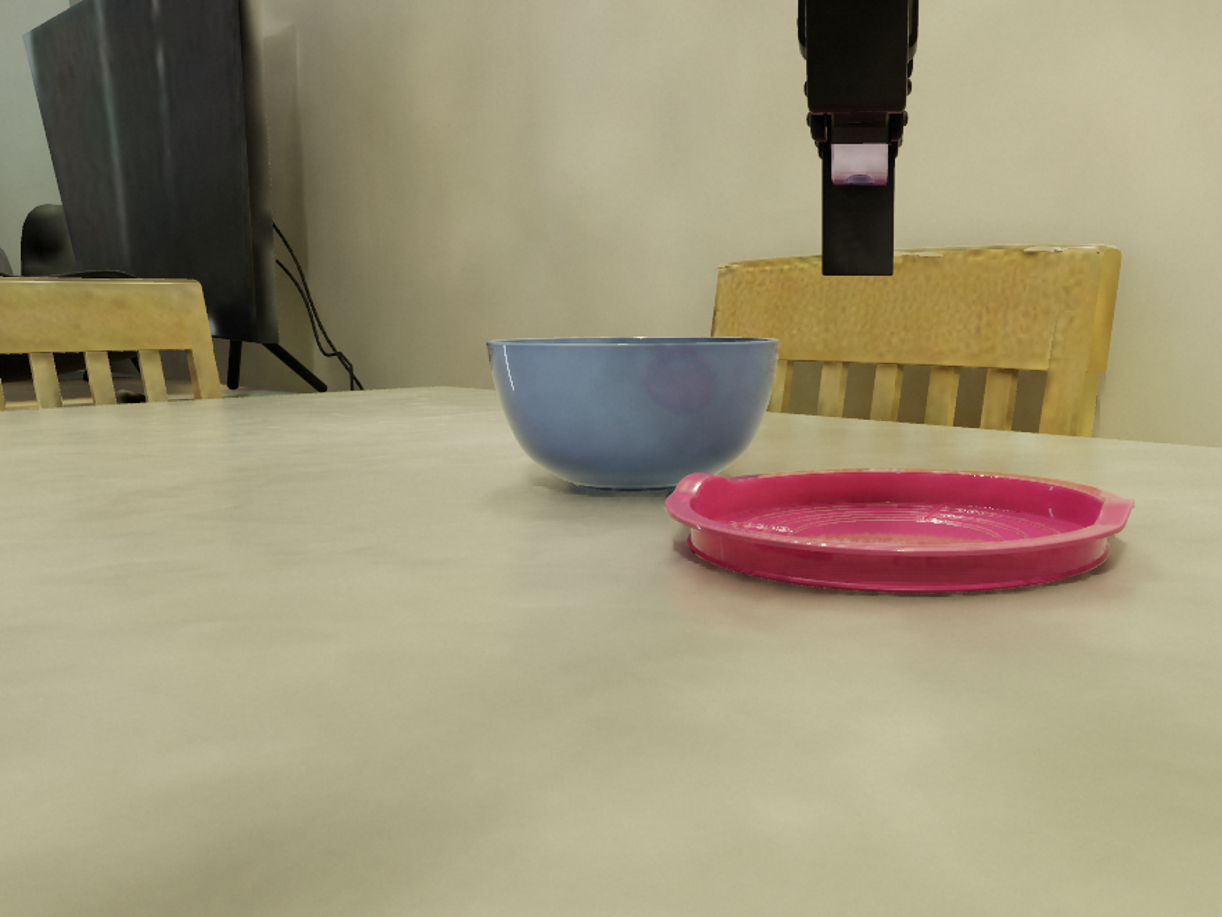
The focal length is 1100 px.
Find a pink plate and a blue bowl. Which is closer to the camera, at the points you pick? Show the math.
Pink plate: pixel (848, 546), depth: about 33.8 cm
Blue bowl: pixel (678, 425), depth: about 51.5 cm
Depths: 33.8 < 51.5
Answer: pink plate
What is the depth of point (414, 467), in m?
0.641
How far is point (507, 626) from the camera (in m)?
0.314
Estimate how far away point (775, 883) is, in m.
0.173
